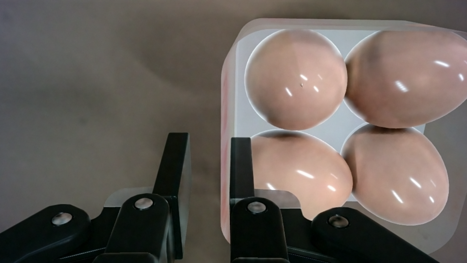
Where does the egg located at (282, 78) sit, left or right, with respect to the gripper? right
Is the gripper lined up with point (2, 120) to within 2 in? (yes/no) no
Is the separation between point (5, 76) and the tool tip below 1.9 in? (yes/no) no
how far should the hand go to the side and up or down to be in front of point (417, 8)
In inches, please. Roughly is fine. 3 in to the right, then 2 in up
Using the camera on my hand, how far up or down is the egg located at (282, 78) from where I point? In inches, please. Roughly is fine. 1 in up
Would point (417, 8) remain out ahead of the end effector after it moves 4.6 in forward? (yes/no) no
